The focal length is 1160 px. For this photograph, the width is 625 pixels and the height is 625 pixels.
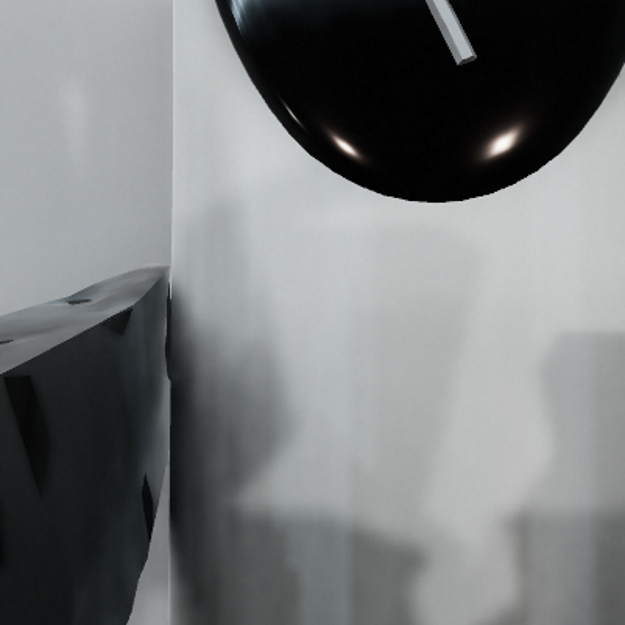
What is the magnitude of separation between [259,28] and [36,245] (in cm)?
7.2

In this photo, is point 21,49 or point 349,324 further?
point 21,49

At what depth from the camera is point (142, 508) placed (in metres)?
0.083

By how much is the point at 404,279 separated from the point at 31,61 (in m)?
0.088

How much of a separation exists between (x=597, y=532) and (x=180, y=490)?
0.029 m

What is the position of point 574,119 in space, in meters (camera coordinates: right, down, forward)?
(0.018, -0.013, 0.080)

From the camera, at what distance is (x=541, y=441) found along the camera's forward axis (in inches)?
3.03

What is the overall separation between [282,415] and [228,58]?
0.026 metres

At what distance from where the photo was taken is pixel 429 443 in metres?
0.077

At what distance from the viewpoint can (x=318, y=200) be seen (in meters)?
0.080

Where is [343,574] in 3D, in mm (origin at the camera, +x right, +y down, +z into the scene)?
(2, 17, 76)

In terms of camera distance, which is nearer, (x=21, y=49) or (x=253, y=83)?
(x=253, y=83)

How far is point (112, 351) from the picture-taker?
0.075 meters

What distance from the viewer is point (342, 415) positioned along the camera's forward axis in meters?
0.078

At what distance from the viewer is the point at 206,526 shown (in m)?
0.080

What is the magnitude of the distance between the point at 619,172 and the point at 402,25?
0.060 feet

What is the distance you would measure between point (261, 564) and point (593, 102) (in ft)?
0.128

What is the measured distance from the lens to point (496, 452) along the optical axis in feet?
0.252

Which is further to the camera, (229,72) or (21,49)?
(21,49)

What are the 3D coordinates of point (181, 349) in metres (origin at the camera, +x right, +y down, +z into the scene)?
(-0.009, 0.003, 0.084)

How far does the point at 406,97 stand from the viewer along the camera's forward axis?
0.079 m
